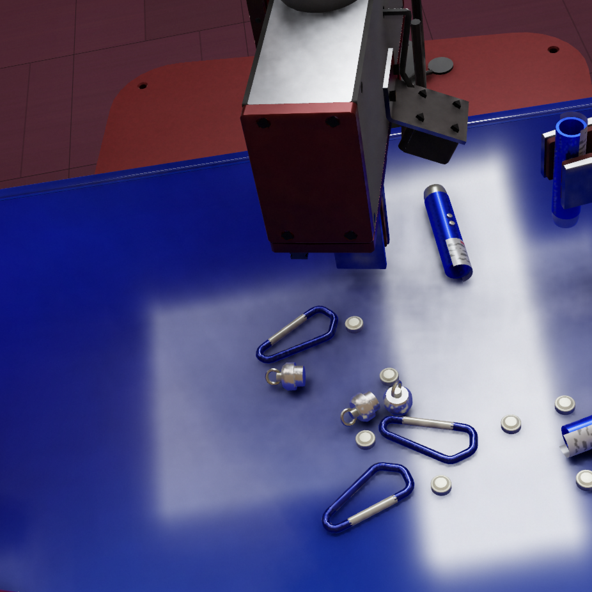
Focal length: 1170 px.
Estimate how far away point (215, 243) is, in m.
0.629
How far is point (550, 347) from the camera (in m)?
0.546
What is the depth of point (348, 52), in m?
0.440
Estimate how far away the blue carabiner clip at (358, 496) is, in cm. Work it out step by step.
Actual size: about 4.3 cm
Opposite edges: (321, 517), (409, 470)
Size in the image = sqrt((409 - 321)^2 + (517 - 470)^2) = 100 px
Depth = focal length * actual size / size in the image = 1170 * 4.3 / 100 = 50.3 cm
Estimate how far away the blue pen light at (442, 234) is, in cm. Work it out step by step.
Actual size: about 1.3 cm
Opposite edges: (434, 237), (459, 229)
Size in the image = sqrt((459 - 434)^2 + (237 - 229)^2) = 26 px
Depth = focal length * actual size / size in the image = 1170 * 1.3 / 26 = 58.5 cm
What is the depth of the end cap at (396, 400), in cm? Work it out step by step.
Actual size: about 1.4 cm
Opposite edges: (387, 410), (409, 389)
Size in the image = sqrt((409 - 387)^2 + (410 - 389)^2) = 30 px
Depth = focal length * actual size / size in the image = 1170 * 1.4 / 30 = 54.6 cm
